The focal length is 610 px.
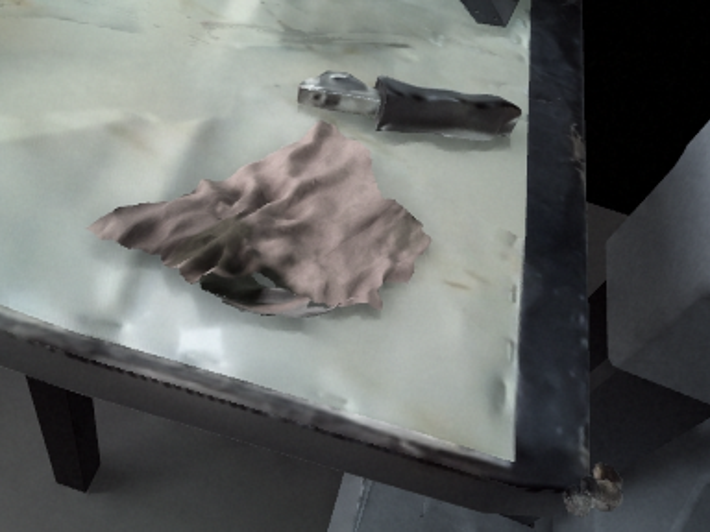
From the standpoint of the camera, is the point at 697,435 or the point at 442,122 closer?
the point at 442,122

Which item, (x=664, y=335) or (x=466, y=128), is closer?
(x=466, y=128)

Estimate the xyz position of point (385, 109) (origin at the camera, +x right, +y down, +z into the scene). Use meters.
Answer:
(0.018, -0.094, 0.372)

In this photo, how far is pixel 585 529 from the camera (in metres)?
0.799

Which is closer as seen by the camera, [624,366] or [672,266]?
[672,266]

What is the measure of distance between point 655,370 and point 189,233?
43.5 centimetres

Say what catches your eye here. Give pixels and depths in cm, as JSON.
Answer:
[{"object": "pink cloth rag", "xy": [322, 200], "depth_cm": 31.8}]

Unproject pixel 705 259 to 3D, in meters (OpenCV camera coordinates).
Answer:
(0.260, -0.005, 0.472)

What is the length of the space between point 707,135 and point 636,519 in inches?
18.03

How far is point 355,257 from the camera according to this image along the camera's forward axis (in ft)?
1.024

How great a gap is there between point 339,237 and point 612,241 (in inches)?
16.72

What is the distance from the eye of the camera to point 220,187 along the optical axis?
30.7 centimetres

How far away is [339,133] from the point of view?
1.195ft

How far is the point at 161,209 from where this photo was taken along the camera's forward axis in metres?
0.282

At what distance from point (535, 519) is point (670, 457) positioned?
0.651ft

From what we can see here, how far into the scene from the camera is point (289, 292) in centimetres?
27.8

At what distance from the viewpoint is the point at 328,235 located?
0.311 m

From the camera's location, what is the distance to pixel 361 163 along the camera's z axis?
1.136 ft
